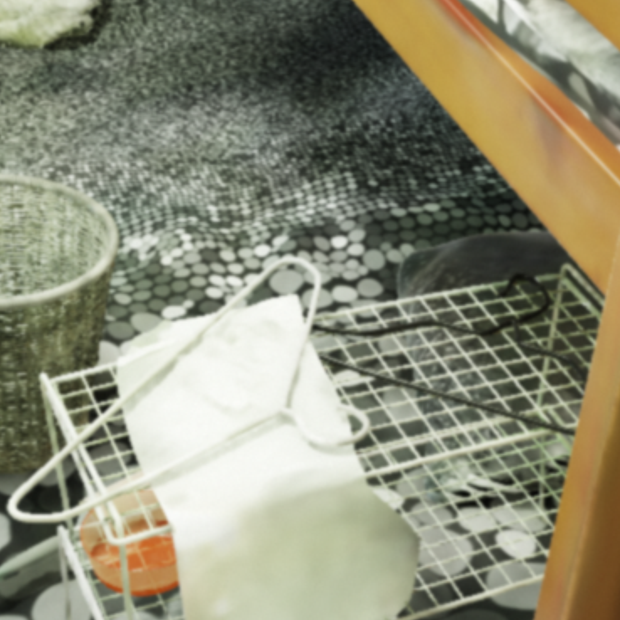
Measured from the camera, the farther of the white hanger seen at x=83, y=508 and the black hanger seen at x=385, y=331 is the black hanger.
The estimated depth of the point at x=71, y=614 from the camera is 1.6 m.
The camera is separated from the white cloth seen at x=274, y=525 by 1.3 m.
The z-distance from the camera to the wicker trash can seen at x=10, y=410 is 1.7 m.
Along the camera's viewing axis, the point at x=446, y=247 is 2.1 m out.
